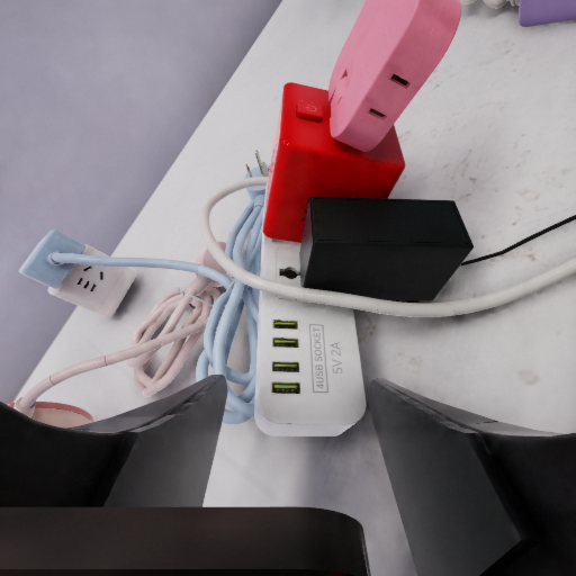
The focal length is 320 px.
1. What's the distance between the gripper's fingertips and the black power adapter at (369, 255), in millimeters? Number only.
60
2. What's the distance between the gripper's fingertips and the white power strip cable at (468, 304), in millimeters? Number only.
88
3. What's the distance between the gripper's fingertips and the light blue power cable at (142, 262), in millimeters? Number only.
155
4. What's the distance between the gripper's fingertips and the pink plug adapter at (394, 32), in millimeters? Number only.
129
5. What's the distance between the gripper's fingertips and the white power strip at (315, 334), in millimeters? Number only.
28
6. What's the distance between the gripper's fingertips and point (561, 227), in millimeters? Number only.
150
